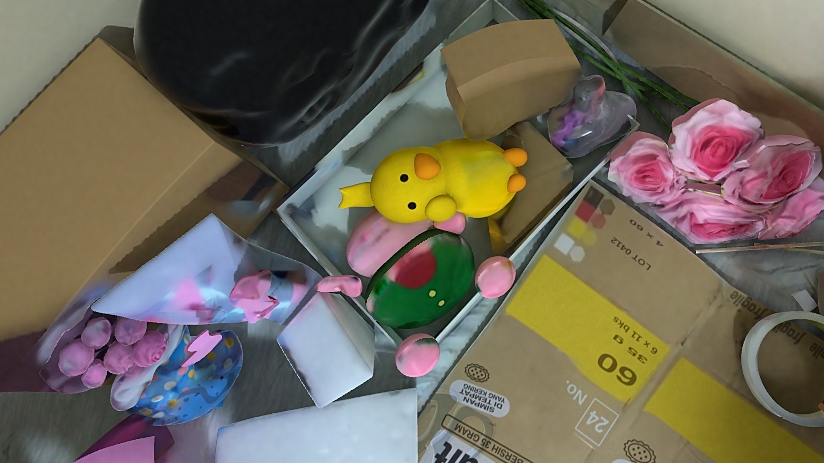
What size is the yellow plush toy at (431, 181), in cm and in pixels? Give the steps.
Physical size ≈ 16.5 cm
Endpoints: (340, 191), (519, 172)
Size in pixels = √((519 − 340)² + (191 − 172)²) = 180 px
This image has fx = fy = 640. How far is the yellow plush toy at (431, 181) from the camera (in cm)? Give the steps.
Distance from the camera = focal length × physical size ÷ size in pixels = 640 × 16.5 ÷ 180 = 58.7 cm
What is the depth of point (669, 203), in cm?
62.2
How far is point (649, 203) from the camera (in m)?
0.629
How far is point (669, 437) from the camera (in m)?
0.583
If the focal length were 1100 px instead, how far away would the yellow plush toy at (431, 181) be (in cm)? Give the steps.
Distance from the camera = focal length × physical size ÷ size in pixels = 1100 × 16.5 ÷ 180 = 100.8 cm
